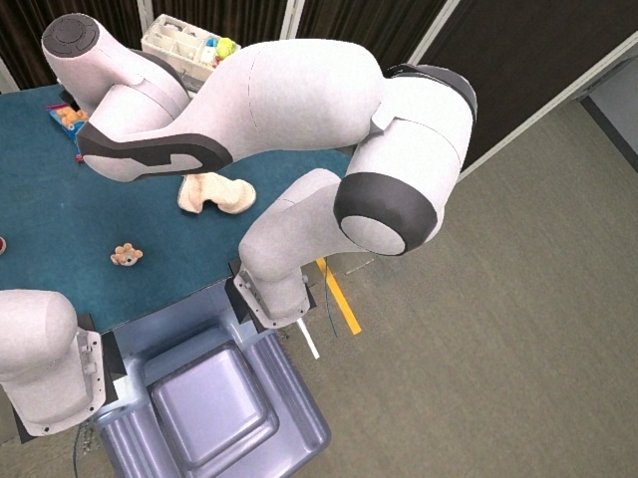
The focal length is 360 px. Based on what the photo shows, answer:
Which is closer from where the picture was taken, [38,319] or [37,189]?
[38,319]

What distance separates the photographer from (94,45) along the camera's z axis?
1.476ft

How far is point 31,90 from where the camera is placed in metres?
0.976

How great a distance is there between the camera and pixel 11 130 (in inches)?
36.27

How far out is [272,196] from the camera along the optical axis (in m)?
1.077

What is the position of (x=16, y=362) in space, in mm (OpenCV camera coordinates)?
(-386, 158, 459)

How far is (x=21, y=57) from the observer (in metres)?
1.330

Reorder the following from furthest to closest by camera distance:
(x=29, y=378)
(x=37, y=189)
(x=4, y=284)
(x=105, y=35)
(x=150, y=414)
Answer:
1. (x=150, y=414)
2. (x=37, y=189)
3. (x=4, y=284)
4. (x=29, y=378)
5. (x=105, y=35)

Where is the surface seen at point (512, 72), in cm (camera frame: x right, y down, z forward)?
(71.7, -61.7, 133.0)

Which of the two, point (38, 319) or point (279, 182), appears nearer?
point (38, 319)

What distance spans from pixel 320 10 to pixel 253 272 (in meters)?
1.239

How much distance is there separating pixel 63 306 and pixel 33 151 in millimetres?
647

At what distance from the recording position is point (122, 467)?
101.0 cm

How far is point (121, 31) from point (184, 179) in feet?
3.189

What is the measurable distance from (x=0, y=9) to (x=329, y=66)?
4.854ft

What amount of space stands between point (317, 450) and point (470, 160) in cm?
135.4

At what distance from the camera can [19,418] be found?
0.709 meters

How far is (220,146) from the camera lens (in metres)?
0.395

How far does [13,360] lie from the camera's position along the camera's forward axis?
1.494 ft

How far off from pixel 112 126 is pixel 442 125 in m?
0.404

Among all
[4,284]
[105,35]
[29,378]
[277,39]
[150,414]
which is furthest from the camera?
[277,39]

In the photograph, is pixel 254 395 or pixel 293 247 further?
pixel 254 395

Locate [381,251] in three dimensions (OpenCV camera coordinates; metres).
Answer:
(0.061, 0.012, 0.353)
